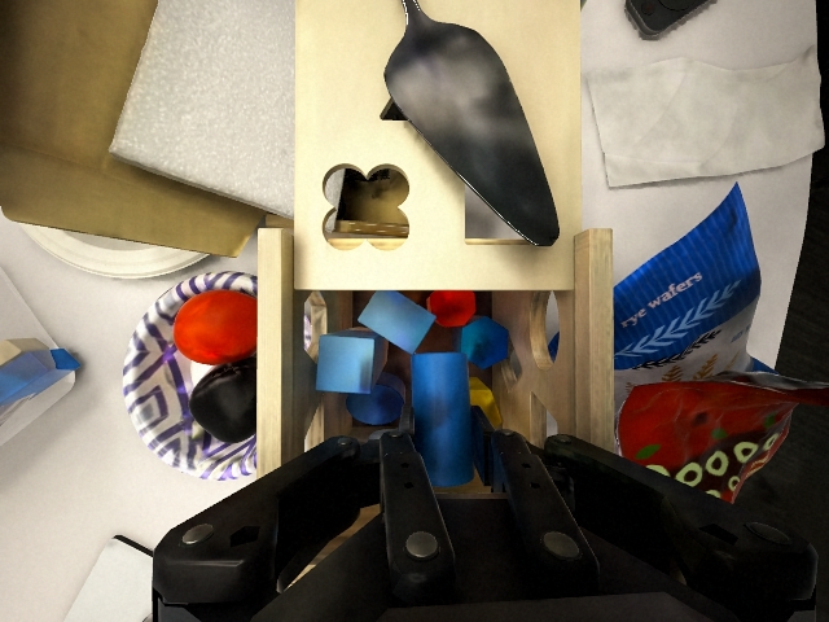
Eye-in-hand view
What is the length of the white cloth at its widest or tallest, whichever is longer? Tell me briefly.

close to 0.203m

Compare the depth of the white cloth and the metal cake server; which is closer to the camera? Tell me briefly.

Going with the metal cake server.

Is the white cloth's width under 0.08m? True or false?

false

